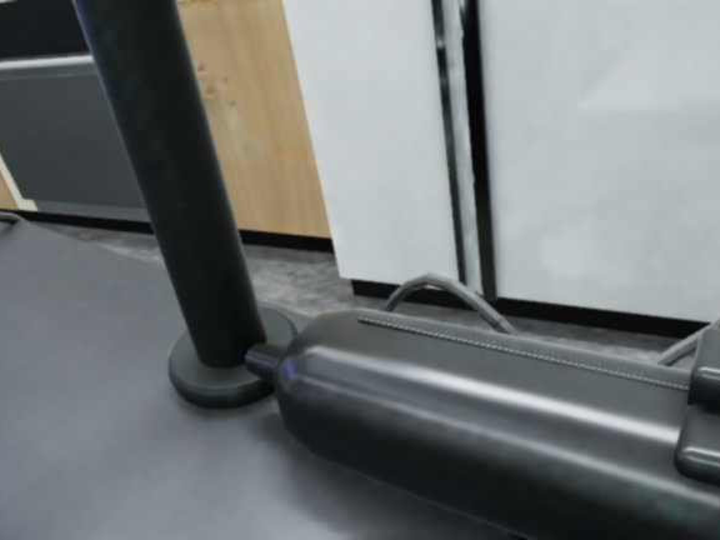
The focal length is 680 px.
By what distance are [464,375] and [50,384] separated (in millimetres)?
179

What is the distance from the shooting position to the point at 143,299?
31.0cm

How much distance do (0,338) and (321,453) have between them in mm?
187

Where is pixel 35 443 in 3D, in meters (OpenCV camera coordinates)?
(-0.118, 0.063, 0.241)

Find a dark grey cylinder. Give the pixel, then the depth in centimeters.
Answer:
(355,396), 18.1 centimeters

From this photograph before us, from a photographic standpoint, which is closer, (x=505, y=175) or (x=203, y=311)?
(x=203, y=311)

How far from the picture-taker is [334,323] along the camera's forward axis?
20.2 centimetres

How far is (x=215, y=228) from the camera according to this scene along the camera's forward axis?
215 mm

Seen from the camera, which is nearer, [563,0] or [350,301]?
[563,0]

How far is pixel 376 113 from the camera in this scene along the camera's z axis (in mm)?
1288

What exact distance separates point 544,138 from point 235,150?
0.805 meters

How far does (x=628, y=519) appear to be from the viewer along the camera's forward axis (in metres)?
0.148

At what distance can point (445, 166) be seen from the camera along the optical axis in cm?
129.3

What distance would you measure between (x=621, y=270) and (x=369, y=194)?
50.2 centimetres

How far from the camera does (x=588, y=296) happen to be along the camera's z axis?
1327 mm

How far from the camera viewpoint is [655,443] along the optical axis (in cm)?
14.8

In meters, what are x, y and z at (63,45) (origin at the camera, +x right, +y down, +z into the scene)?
(-0.756, -0.572, 1.687)

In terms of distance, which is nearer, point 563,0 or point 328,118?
point 563,0
